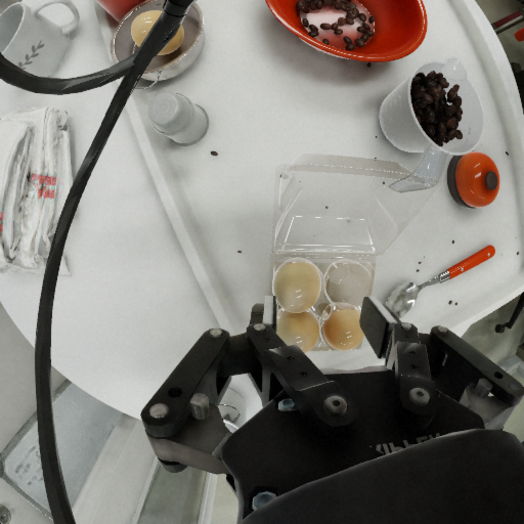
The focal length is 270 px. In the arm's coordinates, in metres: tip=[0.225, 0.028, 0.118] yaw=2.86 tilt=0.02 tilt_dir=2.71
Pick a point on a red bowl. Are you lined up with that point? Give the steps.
Red bowl: pixel (408, 30)
Going straight down, the gripper lands at: (304, 273)
Offset right in the picture ≈ 0.109 m
Offset up in the picture ≈ 0.251 m
Picture right, in the arm's axes = (cos(yaw), sin(yaw)) = (cos(2.86), sin(2.86)) = (-0.961, 0.278)
Picture up, in the arm's axes = (-sin(yaw), cos(yaw)) = (-0.278, -0.961)
Move = offset right × picture right + offset up × picture up = 0.109 × (-0.961, 0.278) + 0.251 × (-0.278, -0.961) = (-0.175, -0.211) m
Goal = tip + move = (0.225, 0.028) + (-0.175, -0.211) = (0.050, -0.183) m
Length of the move = √((-0.175)² + (-0.211)²) = 0.274 m
Lined up (within 0.02 m)? 0.274 ≥ 0.02, so no
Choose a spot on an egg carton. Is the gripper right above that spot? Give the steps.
Egg carton: pixel (350, 192)
Going straight down, the gripper lands at: (304, 273)
Offset right in the picture ≈ 0.033 m
Offset up in the picture ≈ 0.071 m
Picture right, in the arm's axes = (cos(yaw), sin(yaw)) = (cos(2.86), sin(2.86)) = (-0.961, 0.278)
Picture up, in the arm's axes = (-sin(yaw), cos(yaw)) = (-0.278, -0.961)
Move = offset right × picture right + offset up × picture up = 0.033 × (-0.961, 0.278) + 0.071 × (-0.278, -0.961) = (-0.051, -0.059) m
Goal = tip + move = (0.225, 0.028) + (-0.051, -0.059) = (0.174, -0.031) m
Length of the move = √((-0.051)² + (-0.059)²) = 0.078 m
Lined up (within 0.02 m)? 0.078 ≥ 0.02, so no
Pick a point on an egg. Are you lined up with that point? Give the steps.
Egg: pixel (288, 285)
Going straight down, the gripper lands at: (304, 273)
Offset right in the picture ≈ -0.013 m
Offset up in the picture ≈ -0.008 m
Picture right, in the arm's axes = (cos(yaw), sin(yaw)) = (cos(2.86), sin(2.86)) = (-0.961, 0.278)
Picture up, in the arm's axes = (-sin(yaw), cos(yaw)) = (-0.278, -0.961)
Move = offset right × picture right + offset up × picture up = -0.013 × (-0.961, 0.278) + (-0.008) × (-0.278, -0.961) = (0.015, 0.004) m
Goal = tip + move = (0.225, 0.028) + (0.015, 0.004) = (0.240, 0.032) m
Length of the move = √(0.015² + 0.004²) = 0.016 m
Lined up (within 0.02 m)? 0.016 < 0.02, so yes
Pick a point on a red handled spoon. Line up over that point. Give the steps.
Red handled spoon: pixel (403, 304)
Going straight down, the gripper lands at: (304, 273)
Offset right in the picture ≈ 0.134 m
Offset up in the picture ≈ -0.055 m
Picture right, in the arm's axes = (cos(yaw), sin(yaw)) = (cos(2.86), sin(2.86)) = (-0.961, 0.278)
Picture up, in the arm's axes = (-sin(yaw), cos(yaw)) = (-0.278, -0.961)
Move = offset right × picture right + offset up × picture up = 0.134 × (-0.961, 0.278) + (-0.055) × (-0.278, -0.961) = (-0.113, 0.090) m
Goal = tip + move = (0.225, 0.028) + (-0.113, 0.090) = (0.112, 0.118) m
Length of the move = √((-0.113)² + 0.090²) = 0.144 m
Already lined up (within 0.02 m)? 0.144 ≥ 0.02, so no
